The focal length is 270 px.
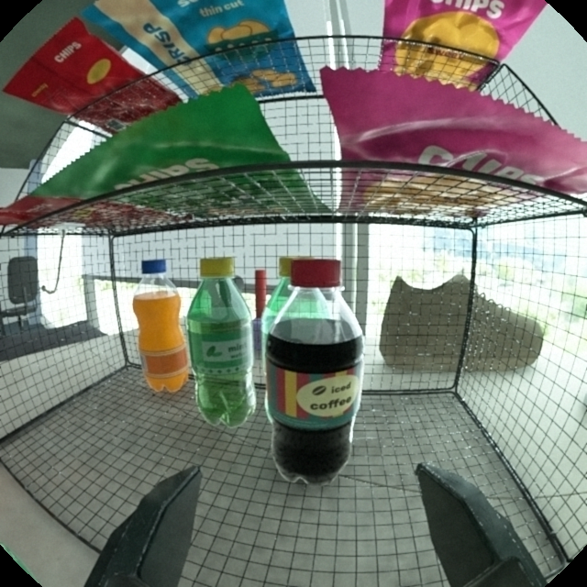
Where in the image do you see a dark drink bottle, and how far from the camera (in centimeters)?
(321, 388), 13.9 centimeters

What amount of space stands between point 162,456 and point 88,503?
0.278 feet

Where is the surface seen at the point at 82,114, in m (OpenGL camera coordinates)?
(-0.268, 0.227, -0.206)

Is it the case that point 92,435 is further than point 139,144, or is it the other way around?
point 92,435

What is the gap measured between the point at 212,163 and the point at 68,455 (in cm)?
28.3

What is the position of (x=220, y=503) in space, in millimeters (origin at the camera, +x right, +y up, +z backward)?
(-54, -156, -149)

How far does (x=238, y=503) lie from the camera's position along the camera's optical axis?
15.1cm

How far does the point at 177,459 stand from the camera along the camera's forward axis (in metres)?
0.185

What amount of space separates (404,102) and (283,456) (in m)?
0.199

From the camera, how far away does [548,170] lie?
6.9 cm

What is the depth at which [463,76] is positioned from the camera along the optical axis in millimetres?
161

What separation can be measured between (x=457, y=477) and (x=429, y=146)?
4.83 inches

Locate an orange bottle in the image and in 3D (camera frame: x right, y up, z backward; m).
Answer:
(152, 314), at (-0.157, -0.023, -0.269)

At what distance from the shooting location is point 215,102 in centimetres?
6.7

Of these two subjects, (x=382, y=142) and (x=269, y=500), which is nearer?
(x=382, y=142)

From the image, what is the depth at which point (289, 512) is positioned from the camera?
0.479 feet

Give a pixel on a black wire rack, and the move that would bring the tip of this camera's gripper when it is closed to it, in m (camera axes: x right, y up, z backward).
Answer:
(277, 167), offset (-0.013, 0.118, -0.021)

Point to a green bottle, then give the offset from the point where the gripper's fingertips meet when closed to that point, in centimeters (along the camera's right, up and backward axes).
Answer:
[223,369], offset (-6.7, 0.1, -13.9)

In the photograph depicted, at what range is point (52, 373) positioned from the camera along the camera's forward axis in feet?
0.985

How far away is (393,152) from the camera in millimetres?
100

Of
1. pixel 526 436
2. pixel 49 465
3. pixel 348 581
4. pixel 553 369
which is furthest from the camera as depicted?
pixel 553 369

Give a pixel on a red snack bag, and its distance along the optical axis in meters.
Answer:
(110, 71), 0.149 meters
